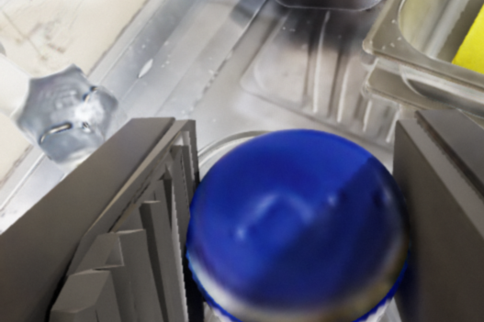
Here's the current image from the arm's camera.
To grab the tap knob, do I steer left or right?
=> left
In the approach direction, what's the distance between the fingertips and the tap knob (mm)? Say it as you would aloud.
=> eighty millimetres
